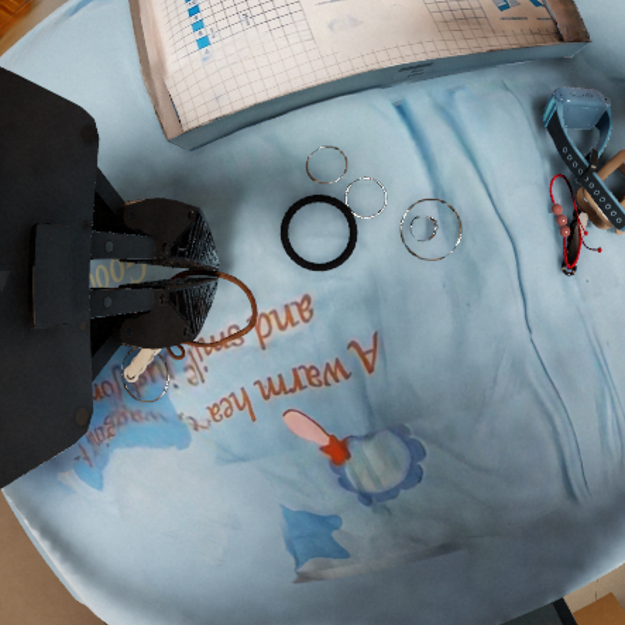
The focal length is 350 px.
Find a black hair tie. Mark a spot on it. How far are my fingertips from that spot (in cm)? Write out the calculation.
Where the fingertips would meet: pixel (211, 273), depth ≈ 19.4 cm
Black hair tie: pixel (329, 267), depth ≈ 24.5 cm
Ahead = object depth - fingertip depth = 24.5 - 19.4 = 5.1 cm
Right of the fingertips ≈ 6.7 cm
Down from the fingertips ≈ -1.1 cm
Total distance = √(ahead² + right² + down²) = √(5.1² + 6.7² + (-1.1)²) = 8.5 cm
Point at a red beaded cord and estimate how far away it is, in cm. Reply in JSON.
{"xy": [557, 213], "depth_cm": 21.7}
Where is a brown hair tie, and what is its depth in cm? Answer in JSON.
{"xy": [251, 301], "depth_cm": 18.9}
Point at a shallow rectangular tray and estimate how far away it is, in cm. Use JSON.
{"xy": [361, 11], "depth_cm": 19.5}
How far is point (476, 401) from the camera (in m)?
0.231
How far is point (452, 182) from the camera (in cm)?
22.4
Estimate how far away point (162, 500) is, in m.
0.250
